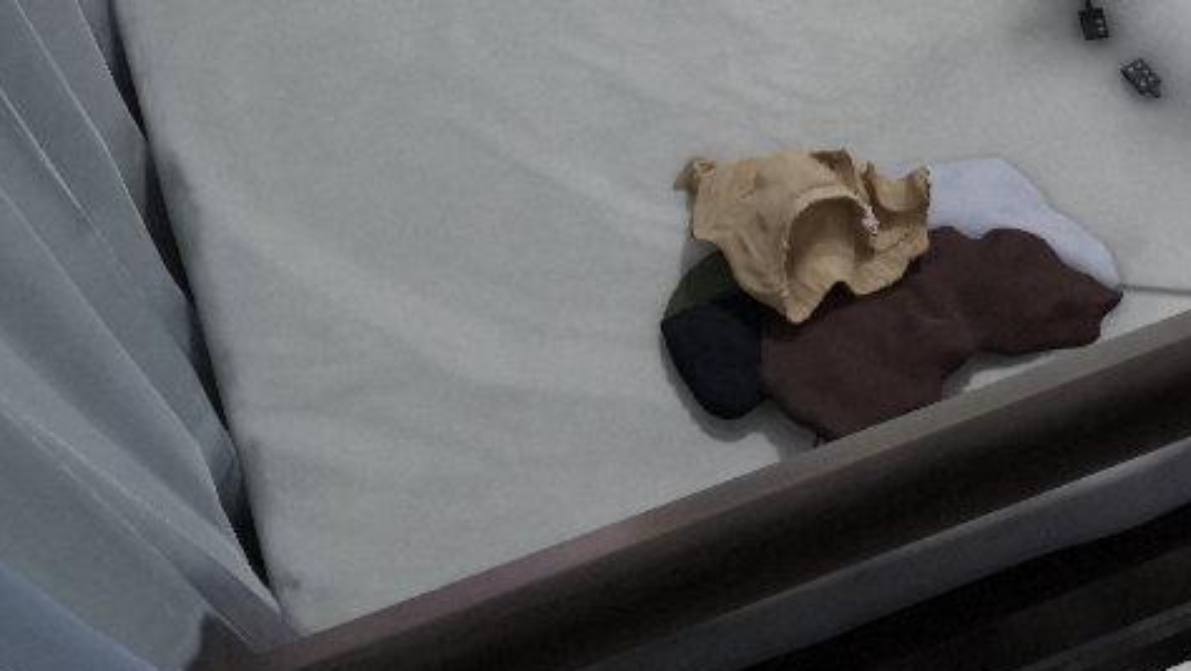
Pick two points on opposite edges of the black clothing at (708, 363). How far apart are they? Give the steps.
True size: about 9.9 cm
Edge pixels: (678, 374), (760, 346)
Apparent size = sqrt((760 - 678)^2 + (374 - 346)^2) = 87 px
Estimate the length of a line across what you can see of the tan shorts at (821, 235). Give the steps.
True size: about 25.7 cm
Edge pixels: (698, 240), (924, 231)
Apparent size = sqrt((924 - 698)^2 + (240 - 231)^2) = 226 px
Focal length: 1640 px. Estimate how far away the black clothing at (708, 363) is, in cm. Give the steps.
Distance = focal length * true size / apparent size = 1640 * 9.9 / 87 = 186.6 cm
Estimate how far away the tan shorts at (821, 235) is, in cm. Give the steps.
Distance = focal length * true size / apparent size = 1640 * 25.7 / 226 = 186.5 cm
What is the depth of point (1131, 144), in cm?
201.6
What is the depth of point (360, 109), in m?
2.05
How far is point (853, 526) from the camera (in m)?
1.53
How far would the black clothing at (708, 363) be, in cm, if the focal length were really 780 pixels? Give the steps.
Distance = focal length * true size / apparent size = 780 * 9.9 / 87 = 88.8 cm
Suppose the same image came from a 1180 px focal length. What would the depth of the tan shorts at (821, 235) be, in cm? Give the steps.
Distance = focal length * true size / apparent size = 1180 * 25.7 / 226 = 134.2 cm
